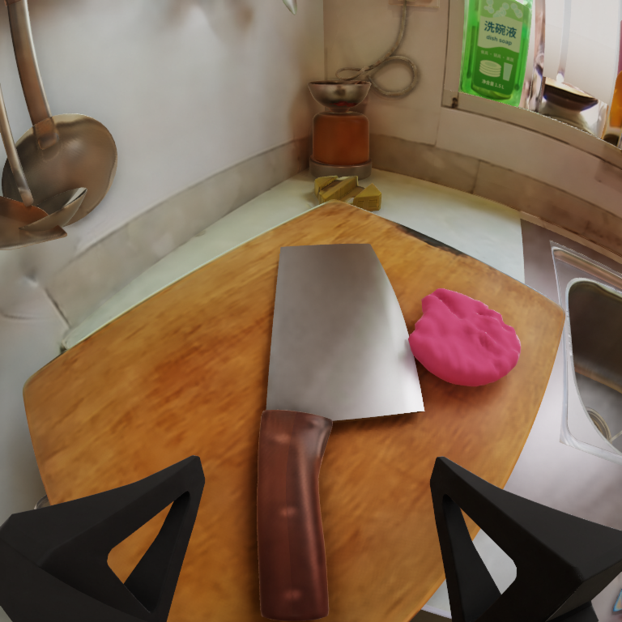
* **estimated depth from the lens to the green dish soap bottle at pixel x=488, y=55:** 12.8 inches
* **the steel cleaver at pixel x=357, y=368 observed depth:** 7.8 inches
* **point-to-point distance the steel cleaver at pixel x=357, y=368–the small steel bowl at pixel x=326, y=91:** 17.4 inches
